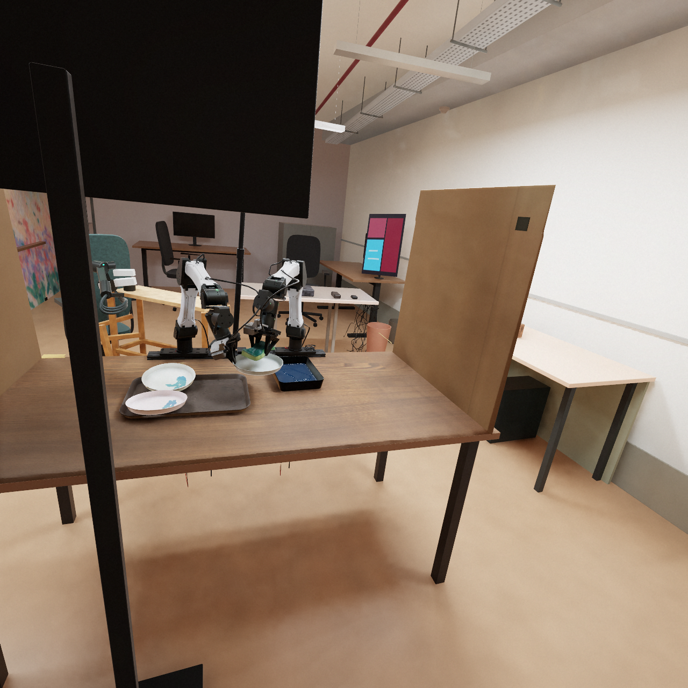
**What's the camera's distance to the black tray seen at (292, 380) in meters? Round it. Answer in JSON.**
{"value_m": 1.6}

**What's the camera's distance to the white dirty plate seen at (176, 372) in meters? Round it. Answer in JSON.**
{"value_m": 1.5}

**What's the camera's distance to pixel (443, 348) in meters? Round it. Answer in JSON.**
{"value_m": 1.6}

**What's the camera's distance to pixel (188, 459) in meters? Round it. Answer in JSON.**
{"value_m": 1.1}

